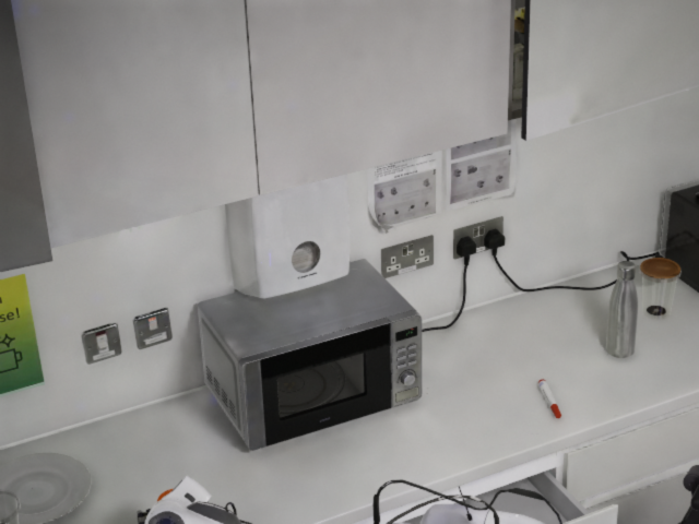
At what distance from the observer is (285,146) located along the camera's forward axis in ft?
9.500

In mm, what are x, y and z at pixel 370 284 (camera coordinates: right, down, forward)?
(50, 53, 3339)

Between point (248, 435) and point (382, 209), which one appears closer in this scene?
point (248, 435)

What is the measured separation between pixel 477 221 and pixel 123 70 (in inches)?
48.12

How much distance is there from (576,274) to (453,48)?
1.062m

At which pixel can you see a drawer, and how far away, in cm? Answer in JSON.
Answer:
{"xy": [608, 468], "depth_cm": 335.4}

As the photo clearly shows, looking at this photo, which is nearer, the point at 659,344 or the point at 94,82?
the point at 94,82

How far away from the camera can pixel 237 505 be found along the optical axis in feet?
10.037

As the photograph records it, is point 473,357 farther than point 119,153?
Yes

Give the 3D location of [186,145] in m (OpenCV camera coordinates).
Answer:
(-0.321, -0.228, 2.792)

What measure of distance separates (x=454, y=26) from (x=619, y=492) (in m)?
1.241

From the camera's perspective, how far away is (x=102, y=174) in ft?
8.982

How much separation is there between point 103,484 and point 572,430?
106.6 cm

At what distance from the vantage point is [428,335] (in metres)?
3.608

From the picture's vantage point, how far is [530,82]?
9.922 feet

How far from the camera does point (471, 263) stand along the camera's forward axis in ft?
11.970

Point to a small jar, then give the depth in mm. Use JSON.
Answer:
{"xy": [653, 305], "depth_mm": 3614}

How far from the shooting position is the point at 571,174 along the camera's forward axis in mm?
3665

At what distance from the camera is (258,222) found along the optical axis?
3138 millimetres

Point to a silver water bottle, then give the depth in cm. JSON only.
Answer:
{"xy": [628, 311], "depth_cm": 341.9}
